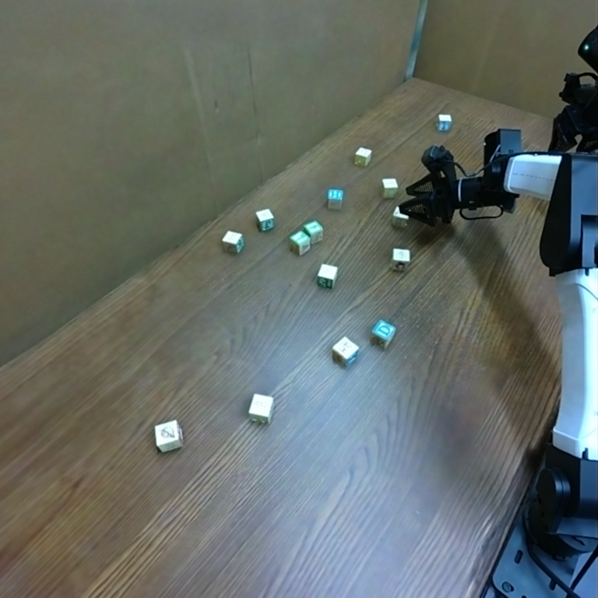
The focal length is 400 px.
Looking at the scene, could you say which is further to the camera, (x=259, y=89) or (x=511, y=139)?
(x=259, y=89)

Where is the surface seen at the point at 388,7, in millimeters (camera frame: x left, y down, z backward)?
(-227, -742, -1019)

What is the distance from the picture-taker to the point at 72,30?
0.52 m

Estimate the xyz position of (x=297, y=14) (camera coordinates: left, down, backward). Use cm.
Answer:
(0.2, -56.2, -79.0)

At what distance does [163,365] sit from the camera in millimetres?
665

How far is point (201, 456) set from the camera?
57.4 centimetres

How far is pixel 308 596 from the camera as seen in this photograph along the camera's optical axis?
47.4cm

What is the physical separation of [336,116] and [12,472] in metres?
1.03

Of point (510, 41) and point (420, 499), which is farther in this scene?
point (510, 41)

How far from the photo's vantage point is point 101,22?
53.5cm

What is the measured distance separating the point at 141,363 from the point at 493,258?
2.281 ft

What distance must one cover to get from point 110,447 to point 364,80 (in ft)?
3.50

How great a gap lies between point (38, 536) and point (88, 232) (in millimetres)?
454

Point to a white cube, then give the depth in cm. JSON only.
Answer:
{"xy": [264, 415], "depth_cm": 57.9}

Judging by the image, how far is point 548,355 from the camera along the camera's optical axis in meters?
0.67

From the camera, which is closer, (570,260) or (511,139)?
(570,260)

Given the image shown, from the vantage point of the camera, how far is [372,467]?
56.3 centimetres

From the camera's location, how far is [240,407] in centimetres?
61.9
